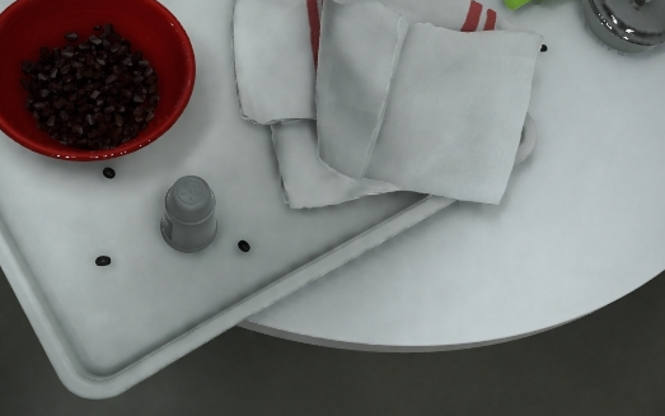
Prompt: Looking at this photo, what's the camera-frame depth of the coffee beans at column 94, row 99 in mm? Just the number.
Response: 641

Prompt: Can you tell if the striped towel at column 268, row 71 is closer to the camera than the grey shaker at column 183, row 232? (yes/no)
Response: No

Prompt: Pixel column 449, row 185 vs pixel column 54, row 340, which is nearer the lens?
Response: pixel column 54, row 340

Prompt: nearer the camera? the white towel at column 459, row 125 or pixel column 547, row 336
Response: white towel at column 459, row 125

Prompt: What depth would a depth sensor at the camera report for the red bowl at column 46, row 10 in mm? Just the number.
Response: 636

